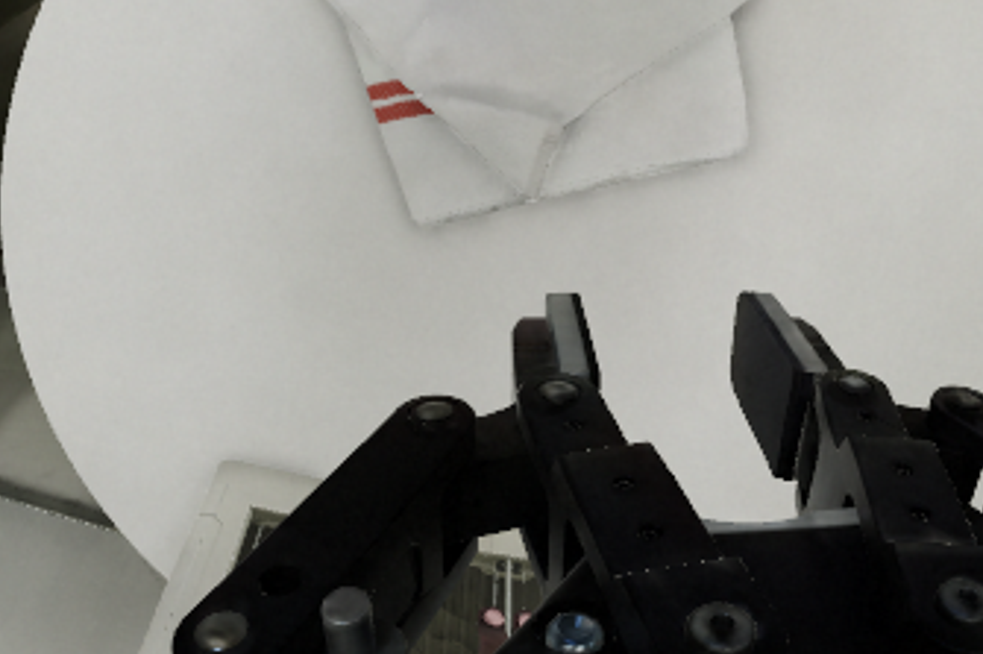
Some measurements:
- Tell me which way, left or right, the TCP should go for the white cloth at (476, 51).
- Left
- Estimate the left/right move needed to align the gripper with pixel (676, 344).
- 10.1 centimeters to the right
- Along the approach direction, how far is the white cloth at (476, 51) past the fingertips?
- Approx. 33.2 centimeters
- I'm aiming for pixel (928, 247): left or right from here?
- Right
- Does pixel (644, 370) lie closer than 19 centimeters to the tips of the claw?
- No
- How much further along its pointing direction must the tool tip go to reach the level of pixel (928, 247)?
- Approx. 33.9 centimeters
- how far away is pixel (676, 344) from the camera in this shot
- Approx. 56.2 centimeters
